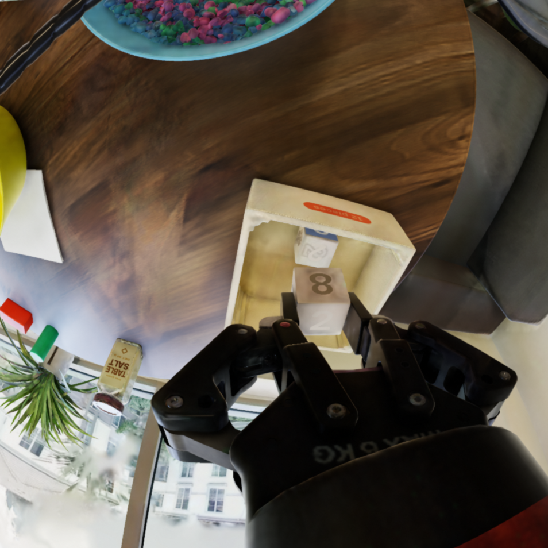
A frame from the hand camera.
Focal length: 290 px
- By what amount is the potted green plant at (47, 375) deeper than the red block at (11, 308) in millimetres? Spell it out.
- Two hundred ninety-one millimetres
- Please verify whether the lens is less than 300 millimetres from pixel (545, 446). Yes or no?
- No
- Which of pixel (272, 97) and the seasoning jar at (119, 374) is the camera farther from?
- The seasoning jar at (119, 374)
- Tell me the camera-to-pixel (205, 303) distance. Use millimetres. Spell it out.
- Three hundred twenty-two millimetres
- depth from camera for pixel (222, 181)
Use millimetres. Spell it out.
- Two hundred thirty-three millimetres
